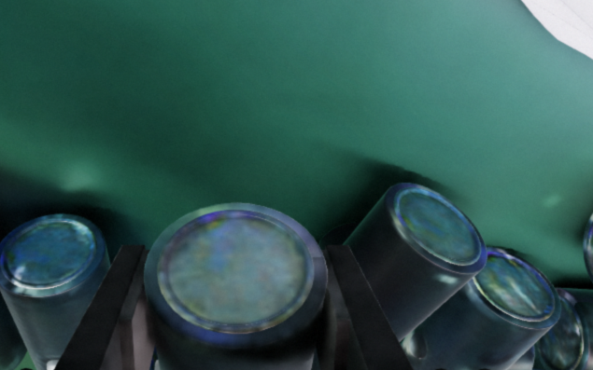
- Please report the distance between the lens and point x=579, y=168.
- 25.5 centimetres from the camera.
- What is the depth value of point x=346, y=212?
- I'd estimate 26.4 centimetres.
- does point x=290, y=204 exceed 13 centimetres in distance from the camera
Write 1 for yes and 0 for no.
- 1
